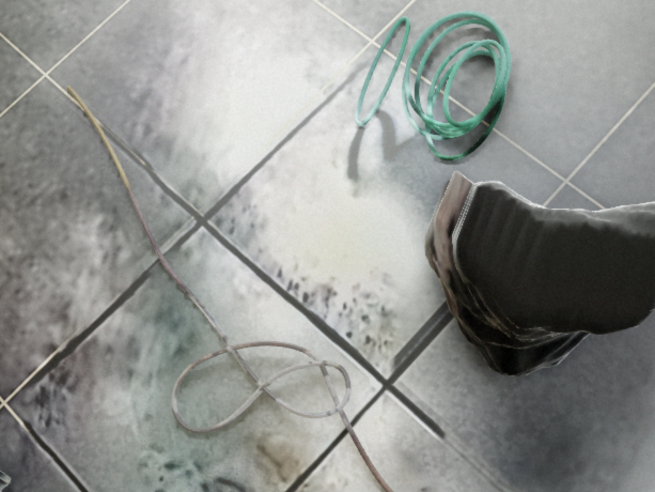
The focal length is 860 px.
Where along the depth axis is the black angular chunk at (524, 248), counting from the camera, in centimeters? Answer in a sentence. Measured from the camera, the black angular chunk at (524, 248) is 108.7 centimeters away.
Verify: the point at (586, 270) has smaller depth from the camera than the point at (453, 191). Yep
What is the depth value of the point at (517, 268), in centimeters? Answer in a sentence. The camera's distance to the point at (517, 268) comes out to 106.5 centimeters.
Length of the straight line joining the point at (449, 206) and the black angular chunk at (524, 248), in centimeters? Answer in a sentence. distance from the point at (449, 206) to the black angular chunk at (524, 248) is roughly 21.8 centimeters
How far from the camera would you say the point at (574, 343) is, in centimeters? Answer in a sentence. The estimated depth of the point at (574, 343) from the camera is 119.4 centimeters.
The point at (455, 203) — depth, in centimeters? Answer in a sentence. Seen from the camera, the point at (455, 203) lies at a depth of 128.9 centimeters.
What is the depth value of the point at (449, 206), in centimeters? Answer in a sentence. The camera's distance to the point at (449, 206) comes out to 128.5 centimeters.
